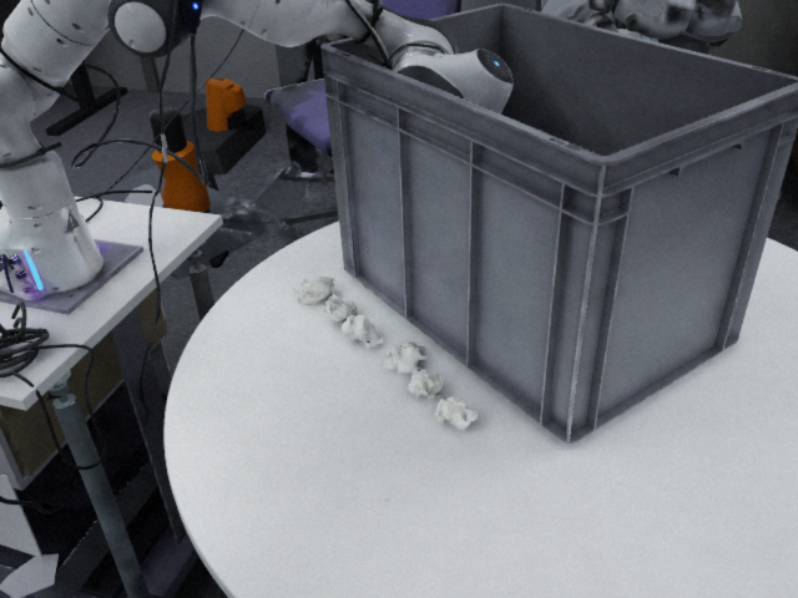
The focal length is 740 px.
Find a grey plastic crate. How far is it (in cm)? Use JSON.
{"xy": [591, 290], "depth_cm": 89.8}
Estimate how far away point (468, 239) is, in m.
1.061
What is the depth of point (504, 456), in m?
1.018
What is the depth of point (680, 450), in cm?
101.5
